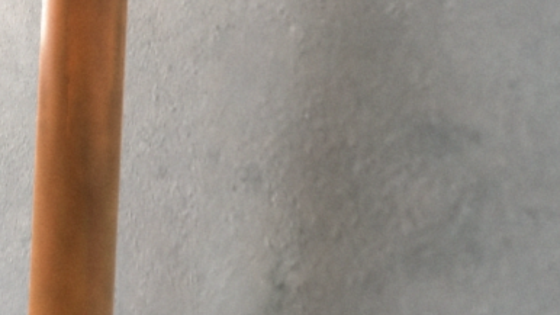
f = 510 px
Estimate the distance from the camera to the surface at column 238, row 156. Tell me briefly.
About 26.7 centimeters.

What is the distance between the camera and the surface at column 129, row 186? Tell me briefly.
30.9 centimeters or so.

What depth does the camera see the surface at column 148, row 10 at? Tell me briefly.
The depth is 29.6 centimeters.

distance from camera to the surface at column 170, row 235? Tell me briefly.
It's 29.3 centimeters away.

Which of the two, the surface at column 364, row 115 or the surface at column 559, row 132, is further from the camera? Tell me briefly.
The surface at column 364, row 115, I'd say.

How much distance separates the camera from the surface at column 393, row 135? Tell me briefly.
It's roughly 22.8 centimeters from the lens.

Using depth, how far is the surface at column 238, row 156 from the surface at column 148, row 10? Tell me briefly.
It comes to 10.9 centimeters.

